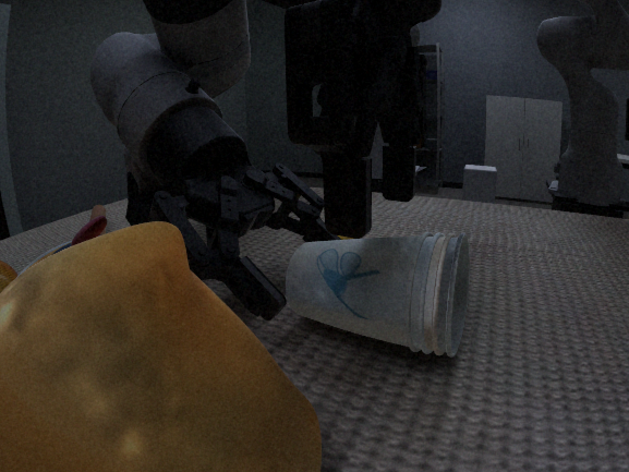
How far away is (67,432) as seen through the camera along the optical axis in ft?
0.135

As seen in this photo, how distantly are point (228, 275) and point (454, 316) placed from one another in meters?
0.147

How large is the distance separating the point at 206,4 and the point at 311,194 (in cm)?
19.0

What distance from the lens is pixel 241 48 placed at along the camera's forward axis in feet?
0.948

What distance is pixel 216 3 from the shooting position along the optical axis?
0.713 feet

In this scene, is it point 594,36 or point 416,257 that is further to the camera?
point 594,36

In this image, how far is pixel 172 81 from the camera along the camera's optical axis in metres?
0.235

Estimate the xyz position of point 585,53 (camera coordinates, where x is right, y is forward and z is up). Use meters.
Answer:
(0.514, 0.397, 0.341)

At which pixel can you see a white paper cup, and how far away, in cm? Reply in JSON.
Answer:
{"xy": [322, 279], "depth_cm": 19.2}

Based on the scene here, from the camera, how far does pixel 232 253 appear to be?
0.628ft

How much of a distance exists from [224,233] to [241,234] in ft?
0.118

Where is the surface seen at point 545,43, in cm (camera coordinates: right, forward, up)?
(45.8, 45.3, 38.1)

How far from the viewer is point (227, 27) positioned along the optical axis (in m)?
0.250

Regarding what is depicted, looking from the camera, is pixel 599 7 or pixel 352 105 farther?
pixel 599 7

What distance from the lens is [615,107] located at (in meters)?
0.396

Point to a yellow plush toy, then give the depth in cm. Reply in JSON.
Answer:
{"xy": [121, 402], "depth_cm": 5.1}

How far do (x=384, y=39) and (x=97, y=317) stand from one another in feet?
0.521

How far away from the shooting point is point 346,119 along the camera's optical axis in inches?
4.57

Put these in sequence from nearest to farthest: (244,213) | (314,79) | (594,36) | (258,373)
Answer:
(258,373) < (314,79) < (244,213) < (594,36)
